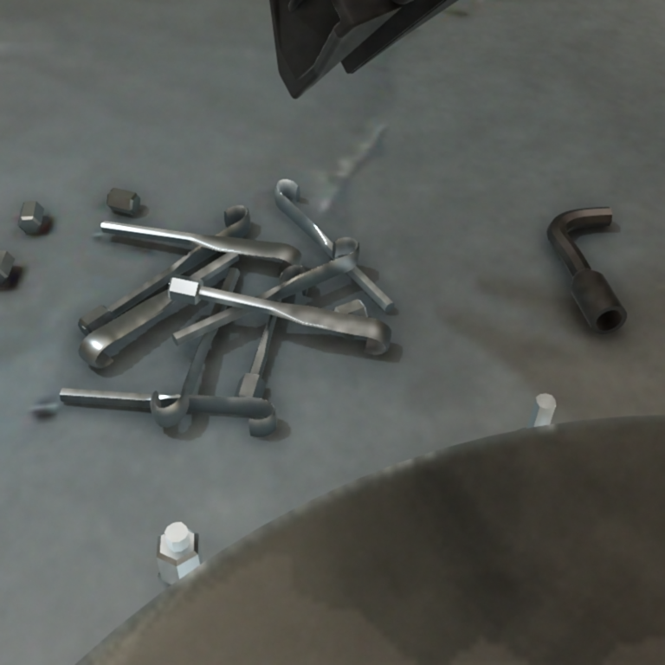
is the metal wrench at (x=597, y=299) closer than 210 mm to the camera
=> No.
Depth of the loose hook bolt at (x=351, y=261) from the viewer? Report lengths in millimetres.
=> 394 mm.
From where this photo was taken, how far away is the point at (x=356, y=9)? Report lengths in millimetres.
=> 250 mm.
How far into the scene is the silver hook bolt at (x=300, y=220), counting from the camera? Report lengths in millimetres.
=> 424 mm.
